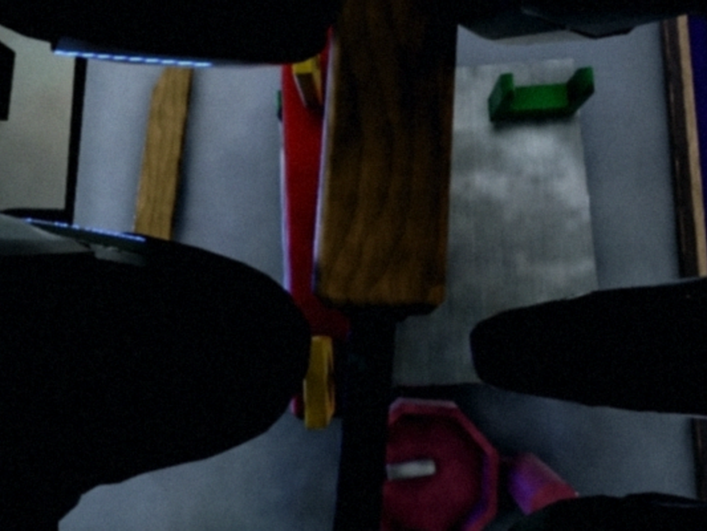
Of point (638,381) and the blade at (364,336), the more remote from the camera is the blade at (364,336).
The photo places the small whitish peg at (410,470) at a depth of 197 mm.
The distance from the camera to point (642,93) minus the distance to point (586,274) comes out to 30 mm.
Point (458,3) is at a depth of 84 mm.
A string stretched from the small whitish peg at (410,470) to point (642,93) would measure 196 mm.
Comparing how far point (646,128) and point (594,360) are from the camera, the nearer is point (594,360).
The distance from the camera to point (272,24) is 80 mm.
